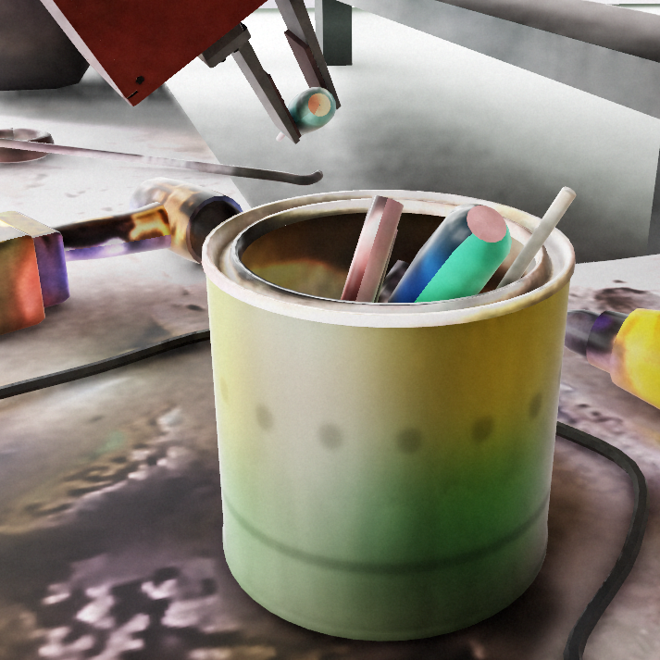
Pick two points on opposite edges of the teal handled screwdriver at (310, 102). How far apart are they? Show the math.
Real span ≈ 2.2 cm
Edges: (304, 90), (322, 126)
Span in the image = √((322 - 304)² + (126 - 90)²) = 40 px
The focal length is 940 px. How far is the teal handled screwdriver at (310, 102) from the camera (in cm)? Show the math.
Depth = focal length · real span / span in the image = 940 · 2.2 / 40 = 51.7 cm
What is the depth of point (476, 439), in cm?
37.2
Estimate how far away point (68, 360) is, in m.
0.63
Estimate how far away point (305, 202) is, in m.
0.47
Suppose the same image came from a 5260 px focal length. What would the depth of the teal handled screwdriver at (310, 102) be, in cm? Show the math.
Depth = focal length · real span / span in the image = 5260 · 2.2 / 40 = 289.3 cm
